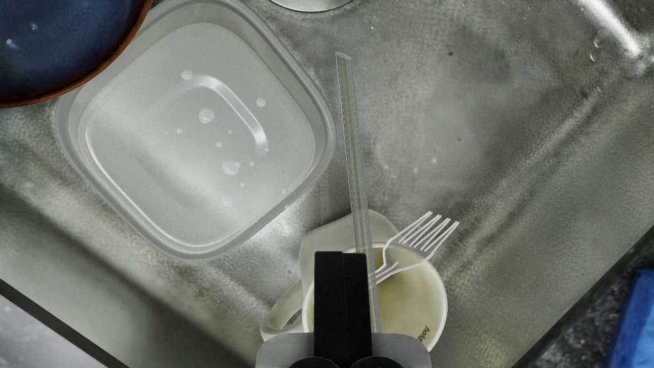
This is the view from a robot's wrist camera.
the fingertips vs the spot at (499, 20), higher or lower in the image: lower
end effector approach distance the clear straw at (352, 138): 24.1 centimetres
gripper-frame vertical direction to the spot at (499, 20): down
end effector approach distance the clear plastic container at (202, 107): 26.1 centimetres
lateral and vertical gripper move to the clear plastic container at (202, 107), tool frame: left: 8.3 centimetres, down: 6.6 centimetres
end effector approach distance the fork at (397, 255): 19.7 centimetres
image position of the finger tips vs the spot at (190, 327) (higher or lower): higher
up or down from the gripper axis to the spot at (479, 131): down
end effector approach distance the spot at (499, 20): 35.4 centimetres
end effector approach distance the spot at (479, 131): 33.0 centimetres
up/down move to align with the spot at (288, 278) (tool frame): down: 22.1 centimetres
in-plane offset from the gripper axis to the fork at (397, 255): right: 3.9 centimetres, down: 13.7 centimetres
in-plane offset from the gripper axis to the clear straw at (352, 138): right: 1.2 centimetres, down: 7.9 centimetres
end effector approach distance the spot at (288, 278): 28.1 centimetres
